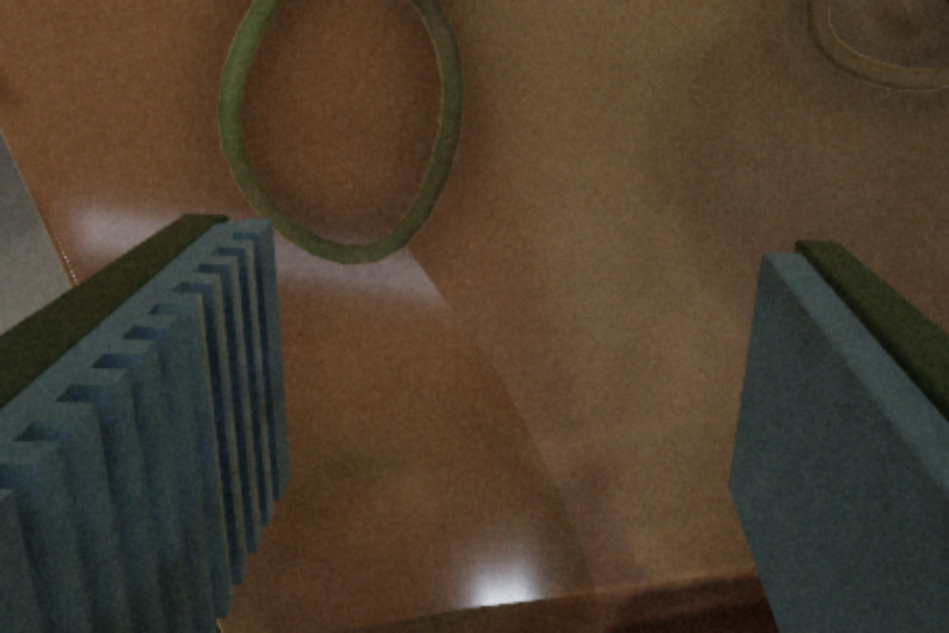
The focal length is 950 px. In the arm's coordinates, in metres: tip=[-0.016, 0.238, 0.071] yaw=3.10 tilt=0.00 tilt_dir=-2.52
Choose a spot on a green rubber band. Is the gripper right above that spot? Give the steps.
Green rubber band: at (450, 132)
Where the gripper would land: (516, 213)
Offset right in the image ≈ -0.008 m
Offset up in the image ≈ 0.012 m
Image right, in the arm's axes = (cos(yaw), sin(yaw)) = (cos(3.10), sin(3.10)) = (-0.999, 0.042)
Image up, in the arm's axes = (-sin(yaw), cos(yaw)) = (-0.042, -0.999)
Move = offset right × image right + offset up × image up = -0.008 × (-0.999, 0.042) + 0.012 × (-0.042, -0.999) = (0.007, -0.012) m
Goal = tip + move = (-0.016, 0.238) + (0.007, -0.012) = (-0.009, 0.226) m
Length of the move = √(0.007² + (-0.012)²) = 0.014 m
Lined up (within 0.02 m)? 0.014 < 0.02, so yes
